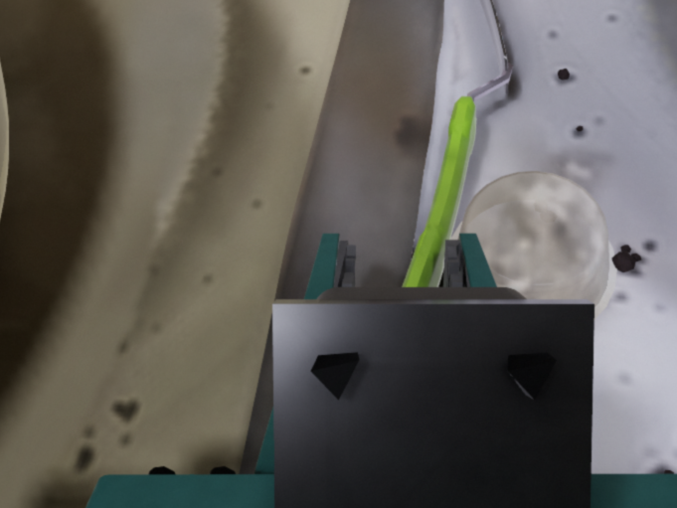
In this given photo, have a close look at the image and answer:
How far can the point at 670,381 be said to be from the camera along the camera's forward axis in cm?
15.5

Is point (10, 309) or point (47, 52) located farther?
point (47, 52)

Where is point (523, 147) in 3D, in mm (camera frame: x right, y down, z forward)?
(57, -33, 197)

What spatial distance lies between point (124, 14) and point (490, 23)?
14.6cm

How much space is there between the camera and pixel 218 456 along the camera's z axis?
0.17 m

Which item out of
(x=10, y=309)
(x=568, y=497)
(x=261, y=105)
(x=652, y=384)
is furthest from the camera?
(x=261, y=105)

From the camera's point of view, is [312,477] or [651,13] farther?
[651,13]

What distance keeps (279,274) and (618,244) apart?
3.70 inches

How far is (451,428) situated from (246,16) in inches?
8.87

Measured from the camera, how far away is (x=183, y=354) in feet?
0.60

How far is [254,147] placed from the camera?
8.47 inches

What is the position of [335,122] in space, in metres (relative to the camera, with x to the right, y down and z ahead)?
(-0.001, -0.042, 0.209)

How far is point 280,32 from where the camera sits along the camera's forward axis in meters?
0.24

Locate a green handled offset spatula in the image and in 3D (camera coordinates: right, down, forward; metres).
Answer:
(449, 199), at (0.030, -0.015, 0.174)

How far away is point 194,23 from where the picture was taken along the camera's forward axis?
0.828 feet

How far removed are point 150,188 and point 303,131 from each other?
0.05m

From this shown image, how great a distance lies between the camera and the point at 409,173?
0.20 m

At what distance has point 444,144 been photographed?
0.20m
